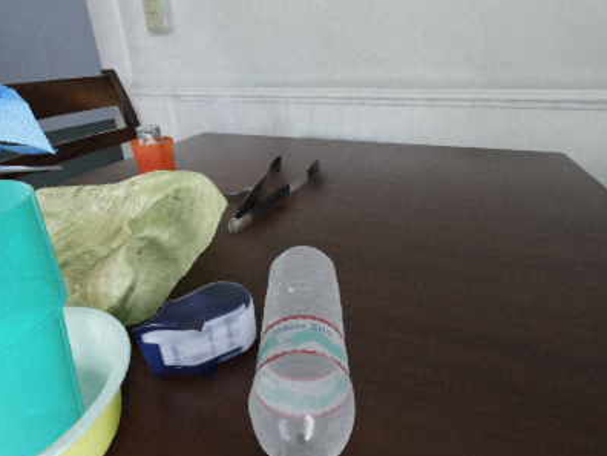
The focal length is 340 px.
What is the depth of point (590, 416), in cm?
22.7
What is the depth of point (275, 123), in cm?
102.7
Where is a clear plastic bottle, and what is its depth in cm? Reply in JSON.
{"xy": [307, 370], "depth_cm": 19.0}
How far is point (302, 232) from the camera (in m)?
0.472
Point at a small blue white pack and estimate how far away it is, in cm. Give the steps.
Position in the image: (183, 338)
Endpoints: (147, 361), (253, 308)
Apparent size = sqrt((253 - 147)**2 + (361 - 308)**2) = 119 px
True size ~ 8.6 cm
Depth = focal length * true size / apparent size = 340 * 8.6 / 119 = 24.6 cm
